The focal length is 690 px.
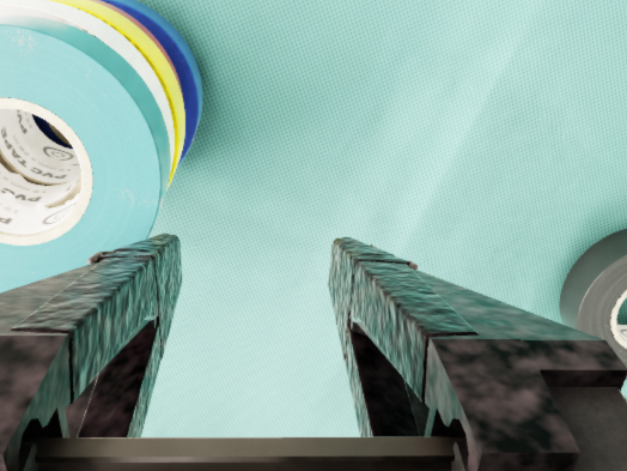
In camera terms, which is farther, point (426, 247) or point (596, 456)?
point (426, 247)

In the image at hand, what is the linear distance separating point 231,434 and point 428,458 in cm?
25.1

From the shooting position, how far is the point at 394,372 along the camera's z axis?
146 millimetres

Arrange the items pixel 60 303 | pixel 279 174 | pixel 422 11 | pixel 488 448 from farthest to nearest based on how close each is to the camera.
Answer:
1. pixel 279 174
2. pixel 422 11
3. pixel 60 303
4. pixel 488 448

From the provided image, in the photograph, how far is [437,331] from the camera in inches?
3.85

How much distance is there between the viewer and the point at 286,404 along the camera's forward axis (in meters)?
0.325

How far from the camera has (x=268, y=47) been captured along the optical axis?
0.855ft

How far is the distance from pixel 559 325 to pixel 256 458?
0.159 feet

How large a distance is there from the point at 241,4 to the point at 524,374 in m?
0.201

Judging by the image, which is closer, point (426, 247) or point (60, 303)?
point (60, 303)

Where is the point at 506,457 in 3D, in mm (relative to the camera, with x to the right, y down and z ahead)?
(22, 25, 79)

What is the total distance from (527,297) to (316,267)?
3.80 inches

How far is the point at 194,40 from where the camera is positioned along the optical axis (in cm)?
25.8

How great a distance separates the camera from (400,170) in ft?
0.932

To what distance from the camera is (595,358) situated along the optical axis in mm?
94

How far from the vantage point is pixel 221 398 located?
322 millimetres

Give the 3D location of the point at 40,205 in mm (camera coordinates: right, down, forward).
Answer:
(-74, -8, 188)
